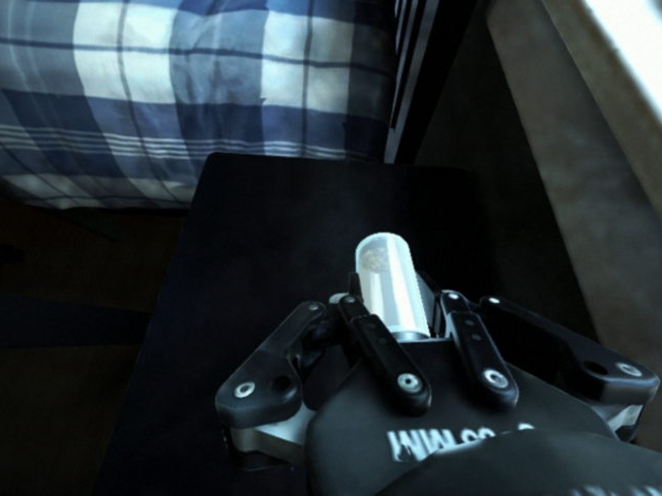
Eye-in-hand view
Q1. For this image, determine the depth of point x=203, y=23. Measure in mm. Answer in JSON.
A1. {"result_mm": 424}

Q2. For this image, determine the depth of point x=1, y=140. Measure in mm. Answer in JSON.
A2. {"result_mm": 512}

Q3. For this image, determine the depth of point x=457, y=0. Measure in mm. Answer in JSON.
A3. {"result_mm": 250}

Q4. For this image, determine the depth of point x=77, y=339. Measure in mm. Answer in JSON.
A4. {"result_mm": 507}

